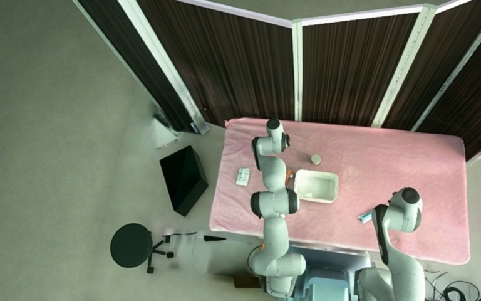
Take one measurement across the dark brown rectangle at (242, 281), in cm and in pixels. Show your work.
True size ≈ 19.7 cm
Edge pixels: (233, 281), (260, 281)
Size in pixels = 260 - 233 = 27 px
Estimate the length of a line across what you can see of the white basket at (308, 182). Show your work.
True size ≈ 24.6 cm
Edge pixels: (294, 183), (337, 189)
Size in pixels = √((337 - 294)² + (189 - 183)²) = 43 px
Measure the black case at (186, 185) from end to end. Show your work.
True size ≈ 46.1 cm
Edge pixels: (175, 151), (193, 205)
Size in pixels = √((193 - 175)² + (205 - 151)²) = 57 px
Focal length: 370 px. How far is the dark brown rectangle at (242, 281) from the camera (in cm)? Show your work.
Distance = focal length × true size / size in pixels = 370 × 19.7 / 27 = 270.0 cm
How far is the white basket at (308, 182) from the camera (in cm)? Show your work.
Distance = focal length × true size / size in pixels = 370 × 24.6 / 43 = 211.7 cm
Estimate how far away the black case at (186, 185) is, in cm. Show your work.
Distance = focal length × true size / size in pixels = 370 × 46.1 / 57 = 299.2 cm
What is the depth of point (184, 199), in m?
2.818
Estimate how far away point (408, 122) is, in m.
2.567
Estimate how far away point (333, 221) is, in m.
2.123
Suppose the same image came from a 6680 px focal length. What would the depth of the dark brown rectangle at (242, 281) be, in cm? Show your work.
Distance = focal length × true size / size in pixels = 6680 × 19.7 / 27 = 4873.9 cm
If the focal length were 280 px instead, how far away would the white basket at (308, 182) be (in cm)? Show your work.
Distance = focal length × true size / size in pixels = 280 × 24.6 / 43 = 160.2 cm
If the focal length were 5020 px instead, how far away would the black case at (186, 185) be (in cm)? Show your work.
Distance = focal length × true size / size in pixels = 5020 × 46.1 / 57 = 4060.0 cm
